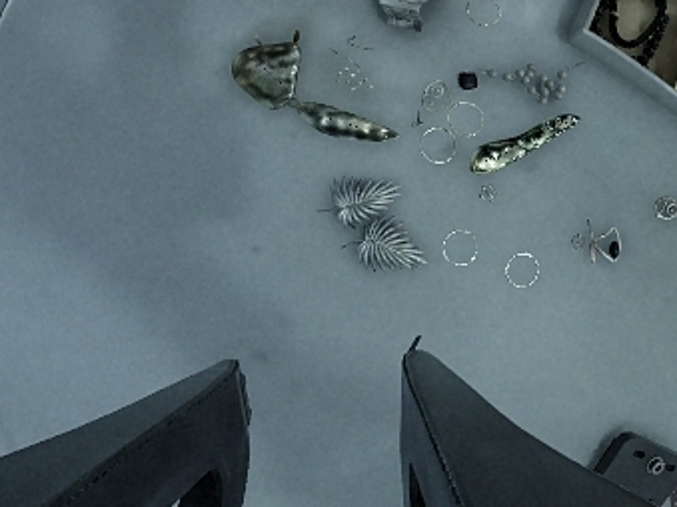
Is the surface at (12, 156) right of the gripper or left of it?
Answer: left
Is the arm lined up on the palm leaf earring at (374, 194), give or take 3 cm?
Answer: yes
Fingertips to the surface at (378, 104), what's the distance?
Answer: 20.5 cm
Measure how far the surface at (12, 156) sits above or below the gripper's centerline in the wrist view.
Answer: up: 2.7 cm
Forward gap along the gripper's axis between gripper tips and the surface at (12, 156)?
Answer: 19.9 cm
Quick one: depth of the palm leaf earring at (374, 194)?
Answer: 24.5 cm
